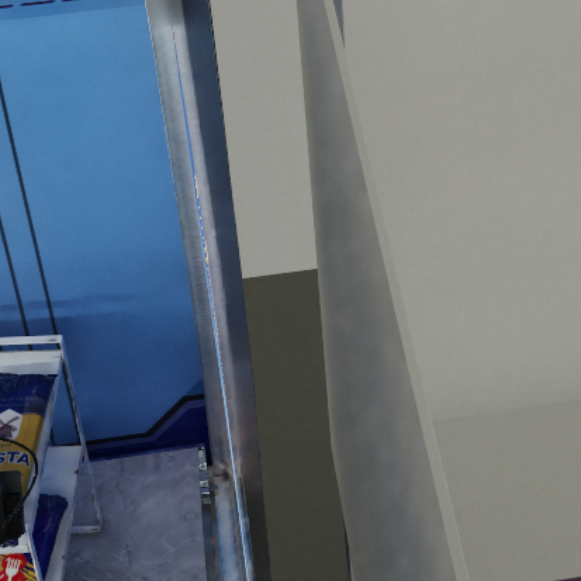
which one closer to camera, point column 249, row 459 or point column 55, row 152? Format: JSON
Answer:
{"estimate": "point column 55, row 152"}
Now find how far point column 121, row 564 is from point column 249, row 459. Use metres. Format: JSON
Answer:
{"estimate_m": 0.24}
What's the spatial distance between point column 170, row 189 and point column 215, row 196? Use metres. Format: JSON
Answer:
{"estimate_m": 0.07}
Camera-to-point column 78, row 553 range? Use metres. Format: JSON
Answer:
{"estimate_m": 2.33}
Now determine: point column 215, row 196 or point column 197, row 450, which is farther from the camera? Format: JSON
Answer:
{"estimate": "point column 197, row 450"}
Camera distance of point column 170, row 189? Use metres. Format: JSON
Answer:
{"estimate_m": 2.14}
Tell me if point column 121, row 564 is nearer to the camera than 1 m. Format: JSON
Answer:
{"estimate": false}
